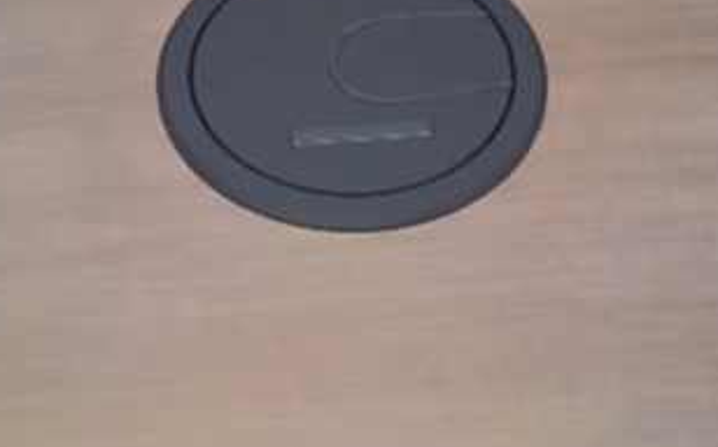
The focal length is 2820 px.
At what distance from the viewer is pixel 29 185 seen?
13.47 inches

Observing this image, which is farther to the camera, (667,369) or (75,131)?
(75,131)

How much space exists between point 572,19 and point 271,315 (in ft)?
0.20

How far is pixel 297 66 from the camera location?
35.2cm

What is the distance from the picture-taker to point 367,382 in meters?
0.32

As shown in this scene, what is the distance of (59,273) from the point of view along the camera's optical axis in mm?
334

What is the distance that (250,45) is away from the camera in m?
0.35

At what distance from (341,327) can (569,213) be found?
0.107 feet

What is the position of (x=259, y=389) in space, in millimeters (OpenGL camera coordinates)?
(-11, -19, -323)

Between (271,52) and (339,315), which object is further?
(271,52)

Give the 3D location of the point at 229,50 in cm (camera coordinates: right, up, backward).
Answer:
(-1.6, 2.2, -35.4)

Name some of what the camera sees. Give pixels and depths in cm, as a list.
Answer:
- dark grey round cable grommet (360,50): 35.4 cm

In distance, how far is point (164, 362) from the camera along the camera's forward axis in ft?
1.07

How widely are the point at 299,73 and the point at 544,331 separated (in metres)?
0.05

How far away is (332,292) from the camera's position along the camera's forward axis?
0.33 meters

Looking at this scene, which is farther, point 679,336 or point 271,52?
point 271,52

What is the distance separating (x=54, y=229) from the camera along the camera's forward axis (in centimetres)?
33.8
